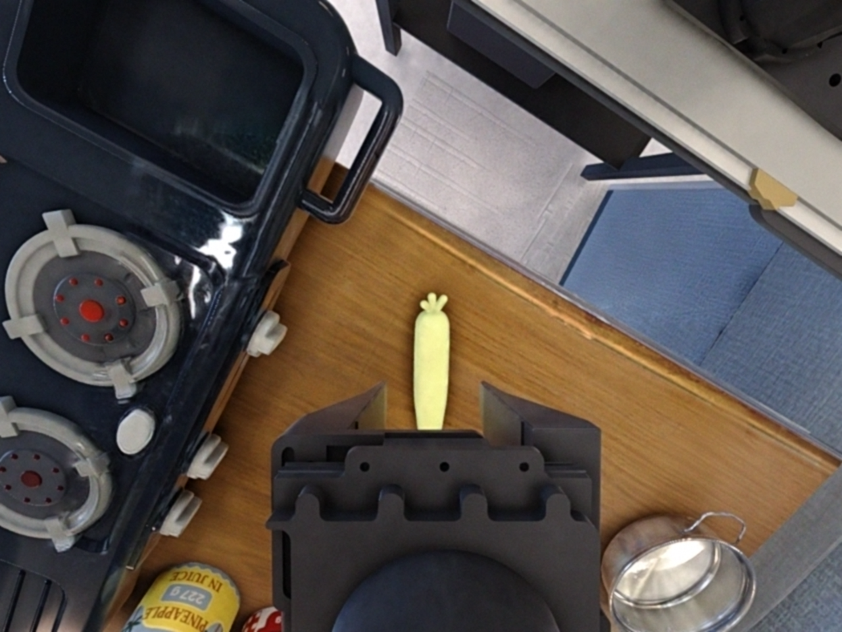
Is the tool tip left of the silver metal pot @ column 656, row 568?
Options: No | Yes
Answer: Yes
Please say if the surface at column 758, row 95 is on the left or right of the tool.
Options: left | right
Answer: right
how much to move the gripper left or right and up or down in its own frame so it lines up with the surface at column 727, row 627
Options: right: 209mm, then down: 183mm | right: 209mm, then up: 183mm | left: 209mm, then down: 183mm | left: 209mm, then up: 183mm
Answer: right: 209mm, then down: 183mm
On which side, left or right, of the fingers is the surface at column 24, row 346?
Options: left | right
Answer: left
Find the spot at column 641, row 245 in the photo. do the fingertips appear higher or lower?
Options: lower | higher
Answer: lower
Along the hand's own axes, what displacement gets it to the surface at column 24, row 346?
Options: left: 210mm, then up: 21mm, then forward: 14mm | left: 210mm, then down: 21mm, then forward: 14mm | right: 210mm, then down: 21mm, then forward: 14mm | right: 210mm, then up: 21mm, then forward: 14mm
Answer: left: 210mm, then up: 21mm, then forward: 14mm
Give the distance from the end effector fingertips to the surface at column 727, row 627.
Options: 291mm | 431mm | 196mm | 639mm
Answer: 291mm
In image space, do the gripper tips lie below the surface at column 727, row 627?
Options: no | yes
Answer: no
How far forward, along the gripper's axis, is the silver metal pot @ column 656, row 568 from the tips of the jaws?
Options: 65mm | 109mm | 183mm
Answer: 109mm
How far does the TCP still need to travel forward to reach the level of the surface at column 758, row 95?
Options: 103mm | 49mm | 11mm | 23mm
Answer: 23mm
